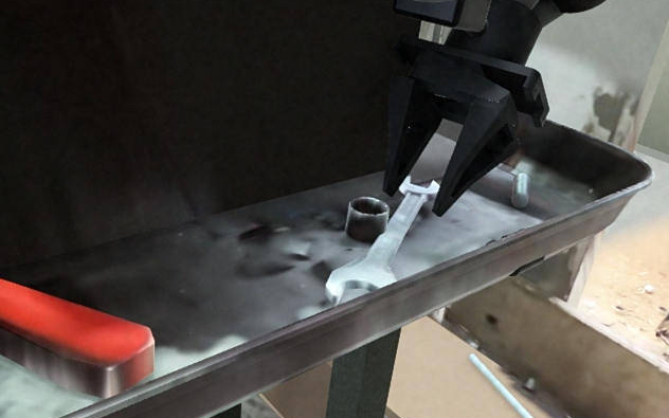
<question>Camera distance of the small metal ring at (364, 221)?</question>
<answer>38.8cm</answer>
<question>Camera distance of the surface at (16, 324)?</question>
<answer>26.7cm</answer>
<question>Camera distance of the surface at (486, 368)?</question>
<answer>117.7cm</answer>
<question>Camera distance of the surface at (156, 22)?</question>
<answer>32.3cm</answer>
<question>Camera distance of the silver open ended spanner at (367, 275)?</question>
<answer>34.9cm</answer>
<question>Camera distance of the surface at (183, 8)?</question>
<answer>32.9cm</answer>
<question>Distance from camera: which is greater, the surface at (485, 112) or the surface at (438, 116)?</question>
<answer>The surface at (438, 116)</answer>
